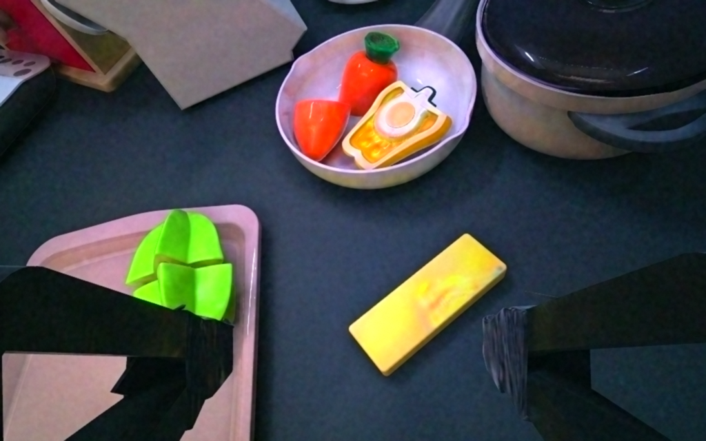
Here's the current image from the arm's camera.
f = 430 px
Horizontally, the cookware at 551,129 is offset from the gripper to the right.
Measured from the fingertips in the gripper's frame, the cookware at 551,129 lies 0.097 meters to the right, 0.075 meters up and 0.092 meters forward.
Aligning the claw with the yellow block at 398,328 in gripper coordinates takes 0.020 meters to the right and 0.019 meters down.
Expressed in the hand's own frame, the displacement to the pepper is 0.030 meters to the right, 0.080 meters up and 0.115 meters forward.
